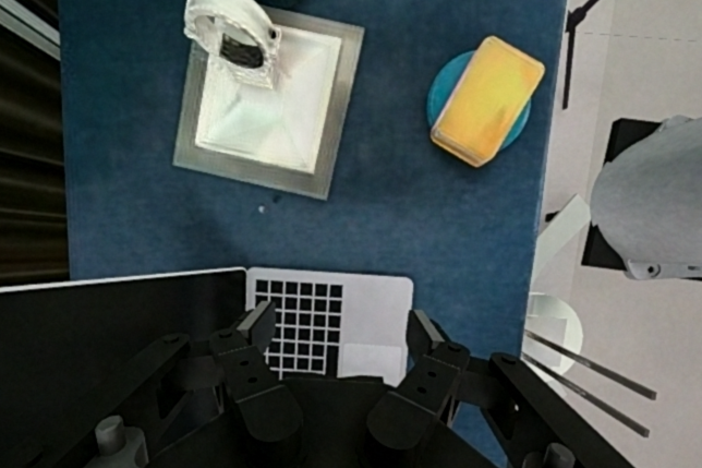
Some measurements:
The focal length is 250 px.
In the wrist camera view, aligning the jaws with the yellow sponge block at x=493, y=100 takes a move of 153 mm to the right and 170 mm up.
Along the gripper's pointing direction, the yellow sponge block at x=493, y=100 lies ahead of the fingertips by 159 mm.
Before approaching point x=192, y=422, the arm must first move 154 mm to the left and 149 mm down.
With respect to the gripper tips, the lateral displacement of point x=609, y=253 is 315 mm to the right.
